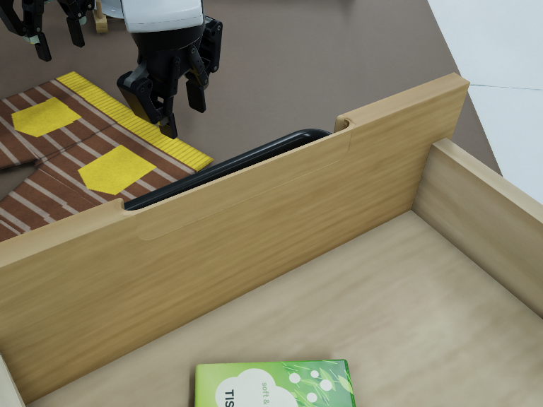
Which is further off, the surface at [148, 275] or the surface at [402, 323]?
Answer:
the surface at [402, 323]
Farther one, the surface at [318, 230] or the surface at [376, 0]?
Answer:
the surface at [376, 0]
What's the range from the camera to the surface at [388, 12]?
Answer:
1123 millimetres
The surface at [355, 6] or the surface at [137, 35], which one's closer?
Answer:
the surface at [137, 35]
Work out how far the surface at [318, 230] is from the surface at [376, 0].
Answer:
941 millimetres
